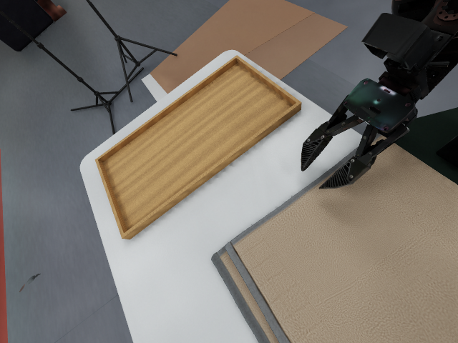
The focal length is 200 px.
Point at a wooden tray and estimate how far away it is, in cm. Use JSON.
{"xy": [237, 153], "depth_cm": 45.4}
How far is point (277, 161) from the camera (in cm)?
44.0
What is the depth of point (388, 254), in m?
0.32
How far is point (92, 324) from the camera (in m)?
1.21
